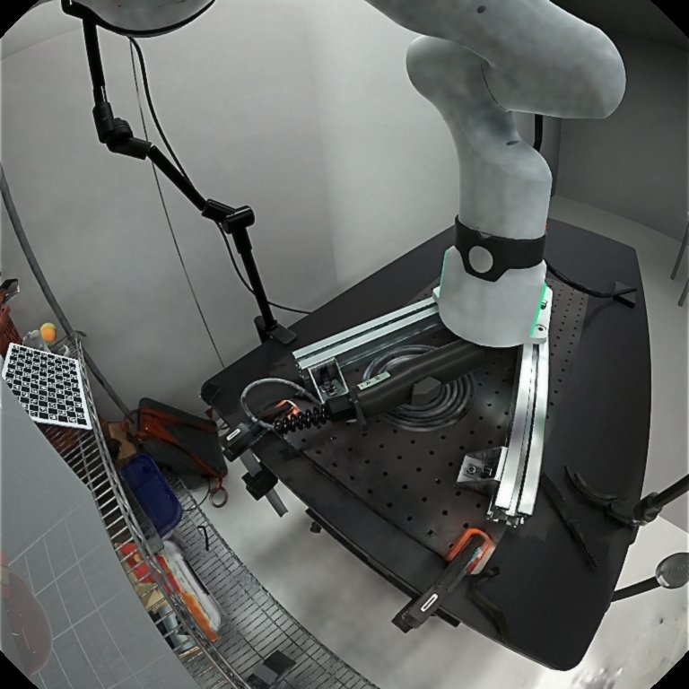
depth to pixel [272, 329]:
53.5cm.
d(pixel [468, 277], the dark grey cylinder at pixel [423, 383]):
13.7cm.
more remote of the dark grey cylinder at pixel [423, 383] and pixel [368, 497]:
The dark grey cylinder at pixel [423, 383].
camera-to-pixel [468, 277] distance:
35.4cm.
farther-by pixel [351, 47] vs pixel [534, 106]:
74.9cm.
